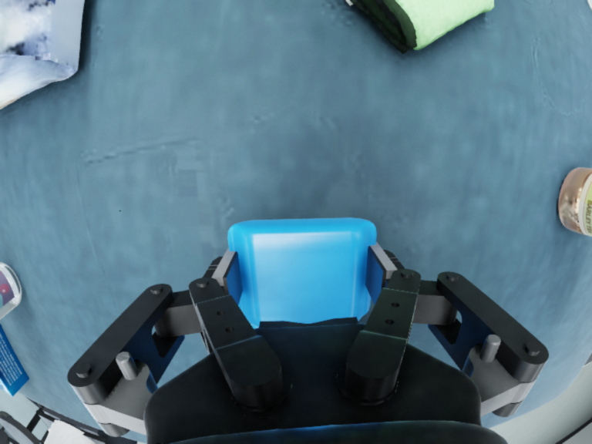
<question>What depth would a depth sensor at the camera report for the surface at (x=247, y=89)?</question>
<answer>Estimated at 16.7 cm.</answer>
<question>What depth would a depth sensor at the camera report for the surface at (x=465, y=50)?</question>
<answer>Estimated at 15.9 cm.</answer>
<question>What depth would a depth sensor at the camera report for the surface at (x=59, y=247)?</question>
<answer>Estimated at 19.6 cm.</answer>
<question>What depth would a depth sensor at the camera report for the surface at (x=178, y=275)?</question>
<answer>Estimated at 20.5 cm.</answer>
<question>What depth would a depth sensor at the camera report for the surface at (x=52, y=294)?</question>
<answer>Estimated at 21.0 cm.</answer>
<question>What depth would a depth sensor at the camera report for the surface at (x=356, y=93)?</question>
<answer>Estimated at 17.0 cm.</answer>
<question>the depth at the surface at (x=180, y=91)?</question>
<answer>16.5 cm, roughly.</answer>
